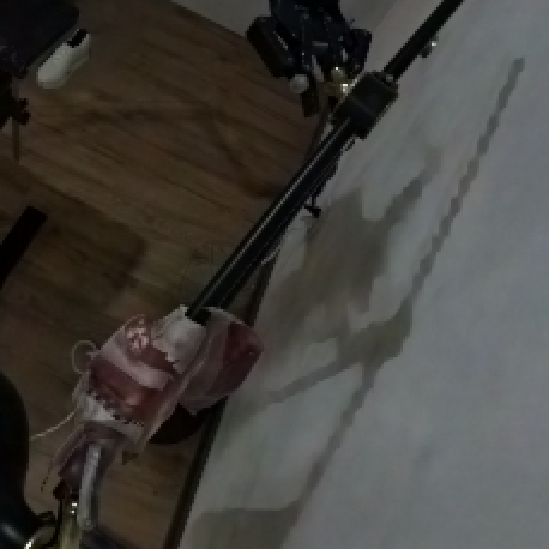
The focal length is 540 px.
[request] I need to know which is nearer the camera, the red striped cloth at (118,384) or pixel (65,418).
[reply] The red striped cloth at (118,384) sits closer.
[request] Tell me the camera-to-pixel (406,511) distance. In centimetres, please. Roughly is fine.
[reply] Roughly 45 centimetres from the viewpoint.
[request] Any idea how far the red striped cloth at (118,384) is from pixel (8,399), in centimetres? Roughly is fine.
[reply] Somewhere around 11 centimetres.
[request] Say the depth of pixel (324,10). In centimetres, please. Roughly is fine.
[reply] It's roughly 50 centimetres from the lens.
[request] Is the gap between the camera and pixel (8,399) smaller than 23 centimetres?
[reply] No
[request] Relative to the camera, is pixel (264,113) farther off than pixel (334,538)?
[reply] Yes
